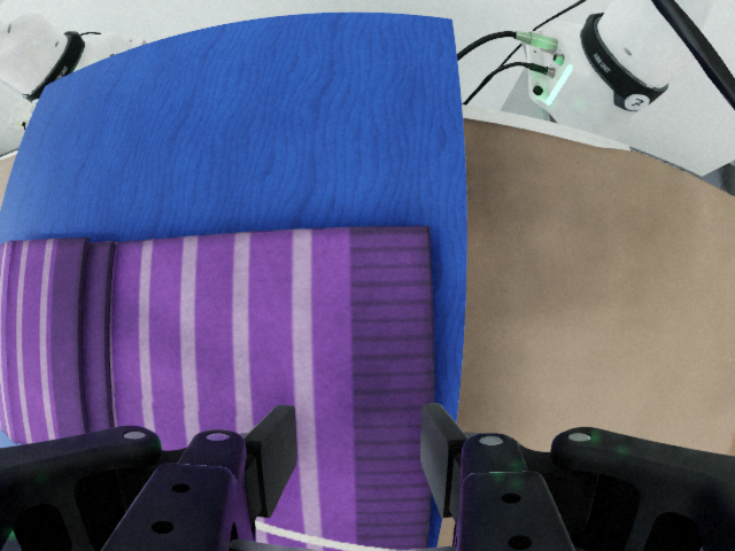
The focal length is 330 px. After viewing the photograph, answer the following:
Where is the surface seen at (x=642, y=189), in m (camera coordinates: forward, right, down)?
(0.241, 0.275, -0.086)

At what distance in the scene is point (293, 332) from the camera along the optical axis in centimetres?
12.5

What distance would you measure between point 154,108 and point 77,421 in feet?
0.60

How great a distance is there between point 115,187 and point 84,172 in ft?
0.13

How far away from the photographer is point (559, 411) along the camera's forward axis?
0.719 ft

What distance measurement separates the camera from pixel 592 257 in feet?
0.77

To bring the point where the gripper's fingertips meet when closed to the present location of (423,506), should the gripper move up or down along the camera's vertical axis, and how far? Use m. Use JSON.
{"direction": "down", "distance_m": 0.046}

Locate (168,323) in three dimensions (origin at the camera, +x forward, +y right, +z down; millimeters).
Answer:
(127, -88, 21)

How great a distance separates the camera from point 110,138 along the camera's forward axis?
0.495 feet

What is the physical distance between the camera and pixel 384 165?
143mm

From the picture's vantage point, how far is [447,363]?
131 millimetres

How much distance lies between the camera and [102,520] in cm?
4.0

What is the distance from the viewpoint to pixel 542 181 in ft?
0.80

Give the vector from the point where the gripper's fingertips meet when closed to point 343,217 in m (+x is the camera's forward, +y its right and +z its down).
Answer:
(0.038, -0.007, -0.078)

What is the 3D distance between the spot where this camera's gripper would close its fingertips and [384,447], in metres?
0.03

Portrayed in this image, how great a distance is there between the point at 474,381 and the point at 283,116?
0.698 feet

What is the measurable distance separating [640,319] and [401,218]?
25.7 cm

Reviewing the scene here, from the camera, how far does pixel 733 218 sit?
23.5 cm

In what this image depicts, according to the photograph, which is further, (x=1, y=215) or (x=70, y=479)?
(x=1, y=215)

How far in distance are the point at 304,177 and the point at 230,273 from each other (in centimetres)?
5.4

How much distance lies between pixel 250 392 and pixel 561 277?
9.25 inches

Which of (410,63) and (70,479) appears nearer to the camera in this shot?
(70,479)

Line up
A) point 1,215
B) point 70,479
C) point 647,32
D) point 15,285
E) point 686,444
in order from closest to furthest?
point 70,479
point 15,285
point 1,215
point 647,32
point 686,444

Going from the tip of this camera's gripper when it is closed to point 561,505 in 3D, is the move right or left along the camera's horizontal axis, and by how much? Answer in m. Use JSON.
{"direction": "right", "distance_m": 0.041}

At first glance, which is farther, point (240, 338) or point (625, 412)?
point (625, 412)

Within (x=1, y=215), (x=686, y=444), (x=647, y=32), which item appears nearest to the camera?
(x=1, y=215)

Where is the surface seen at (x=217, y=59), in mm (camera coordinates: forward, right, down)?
(155, -91, -131)
